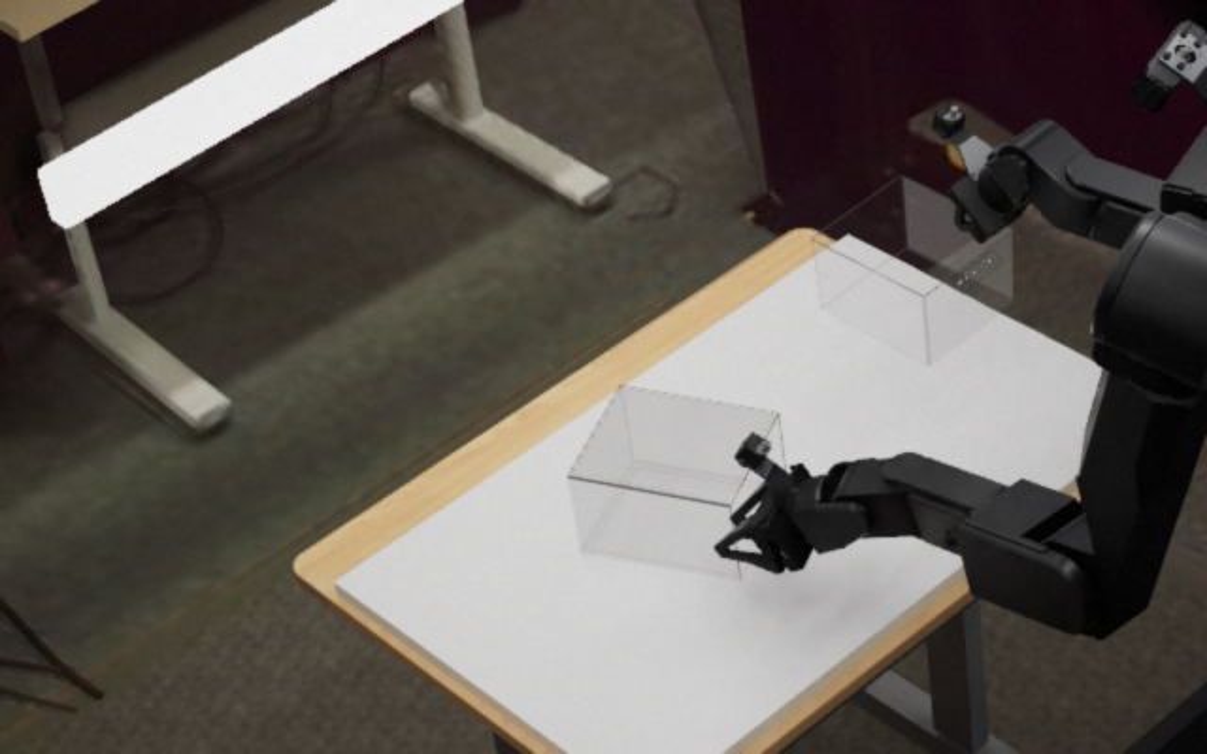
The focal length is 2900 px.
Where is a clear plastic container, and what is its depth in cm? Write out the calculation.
Location: (889, 295)
Opposite edges: (831, 224), (999, 313)
Size in pixels = √((999 − 831)² + (313 − 224)²) = 190 px
Physical size ≈ 20.4 cm
Distance from the camera = focal length × physical size / size in pixels = 2900 × 20.4 / 190 = 311.4 cm
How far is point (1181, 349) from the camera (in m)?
2.36
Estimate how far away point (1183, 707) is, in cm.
121.5
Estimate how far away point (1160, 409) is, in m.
2.44
